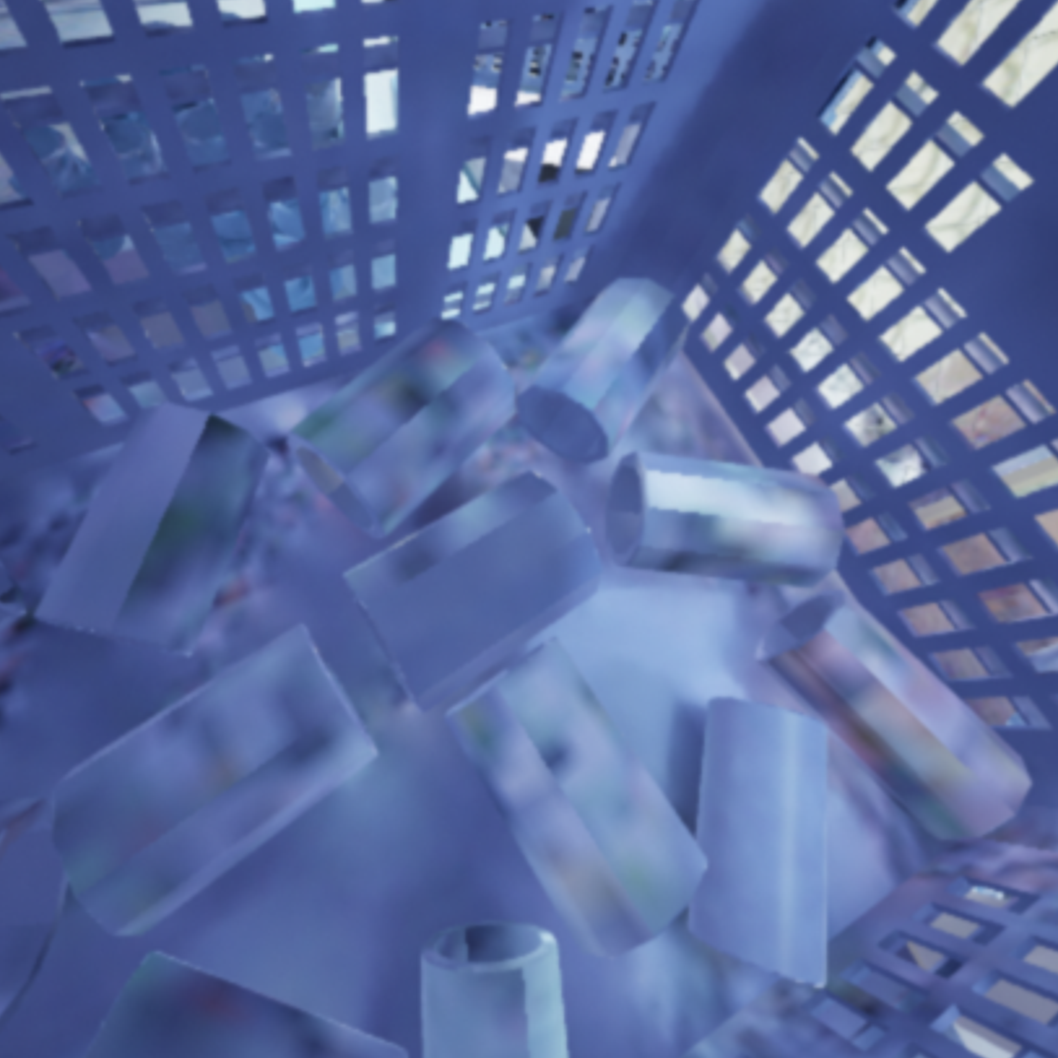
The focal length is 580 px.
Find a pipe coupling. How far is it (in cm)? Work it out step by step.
Pixel: (892, 690)
Endpoints: (853, 761), (935, 678)
Size in the image = sqrt((935 - 853)**2 + (761 - 678)**2) = 117 px
Physical size ~ 4.3 cm
Distance = focal length * physical size / size in the image = 580 * 4.3 / 117 = 21.3 cm
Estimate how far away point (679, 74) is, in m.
0.209
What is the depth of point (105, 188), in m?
0.156
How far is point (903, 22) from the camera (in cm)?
17.6
